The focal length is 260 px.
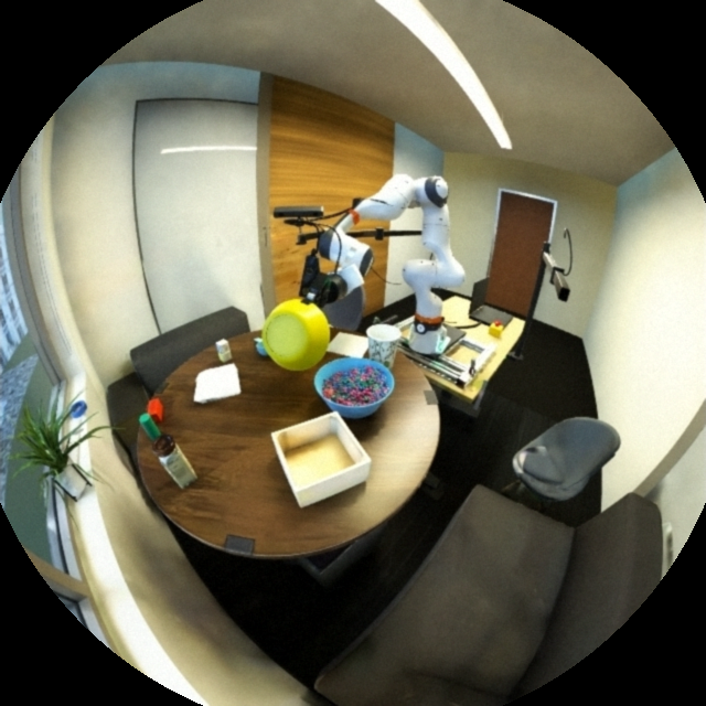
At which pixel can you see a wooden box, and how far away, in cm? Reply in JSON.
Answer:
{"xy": [334, 450], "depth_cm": 48.3}

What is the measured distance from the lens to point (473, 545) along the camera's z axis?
0.78 meters

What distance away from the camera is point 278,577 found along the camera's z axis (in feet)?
3.08

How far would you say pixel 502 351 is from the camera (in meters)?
1.24

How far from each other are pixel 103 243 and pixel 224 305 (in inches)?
43.22

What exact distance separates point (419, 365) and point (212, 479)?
91.7 cm

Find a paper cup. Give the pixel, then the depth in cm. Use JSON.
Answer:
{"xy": [385, 343], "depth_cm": 63.6}

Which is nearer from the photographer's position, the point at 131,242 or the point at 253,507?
the point at 253,507

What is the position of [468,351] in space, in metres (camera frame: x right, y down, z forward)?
(0.575, -0.008, 1.234)

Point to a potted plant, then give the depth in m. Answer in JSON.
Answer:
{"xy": [82, 480], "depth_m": 0.432}

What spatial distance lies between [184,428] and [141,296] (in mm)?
1467

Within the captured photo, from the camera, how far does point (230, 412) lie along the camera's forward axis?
22.35 inches

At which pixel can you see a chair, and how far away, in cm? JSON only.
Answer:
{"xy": [574, 439], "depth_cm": 91.3}

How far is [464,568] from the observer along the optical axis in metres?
0.70

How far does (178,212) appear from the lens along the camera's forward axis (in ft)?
4.39

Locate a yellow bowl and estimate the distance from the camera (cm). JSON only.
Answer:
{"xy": [305, 343], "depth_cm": 56.3}

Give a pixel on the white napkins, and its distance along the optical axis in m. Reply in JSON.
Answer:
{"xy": [206, 382], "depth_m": 0.630}

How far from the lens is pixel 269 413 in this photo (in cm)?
57.3

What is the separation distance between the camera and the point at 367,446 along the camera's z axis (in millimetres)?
502

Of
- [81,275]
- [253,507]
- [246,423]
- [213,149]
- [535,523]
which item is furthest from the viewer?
[213,149]

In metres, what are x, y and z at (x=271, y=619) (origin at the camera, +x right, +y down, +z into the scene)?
(-0.377, 1.239, 0.736)

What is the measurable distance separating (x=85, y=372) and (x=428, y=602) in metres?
1.97
